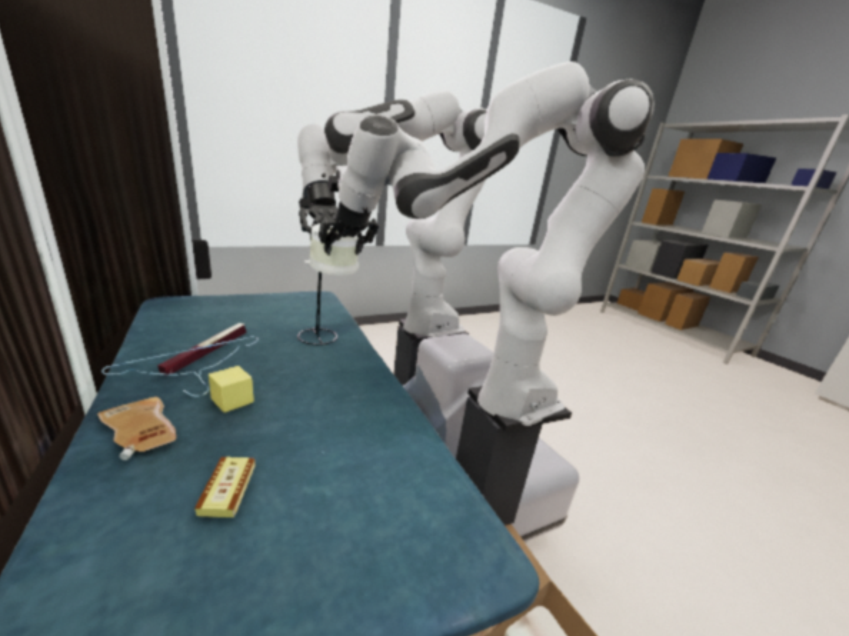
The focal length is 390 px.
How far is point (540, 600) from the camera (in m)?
1.04
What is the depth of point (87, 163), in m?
1.29
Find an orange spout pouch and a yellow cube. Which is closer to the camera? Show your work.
Orange spout pouch: pixel (150, 425), depth ≈ 80.0 cm
Yellow cube: pixel (233, 379), depth ≈ 89.3 cm
Compare the depths: 80.0 < 89.3
Answer: orange spout pouch
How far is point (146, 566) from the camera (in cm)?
55.7
